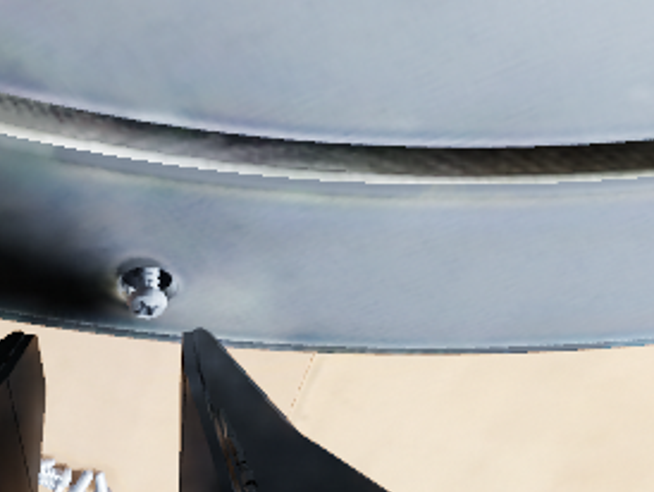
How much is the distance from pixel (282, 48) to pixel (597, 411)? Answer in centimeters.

~14.5 centimeters

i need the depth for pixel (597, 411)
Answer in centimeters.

~20.5 centimeters

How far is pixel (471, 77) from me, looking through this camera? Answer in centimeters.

~8.9 centimeters

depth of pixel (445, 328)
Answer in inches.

~4.7 inches

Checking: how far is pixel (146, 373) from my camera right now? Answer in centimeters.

~18.1 centimeters

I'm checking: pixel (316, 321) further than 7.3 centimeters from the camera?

Yes

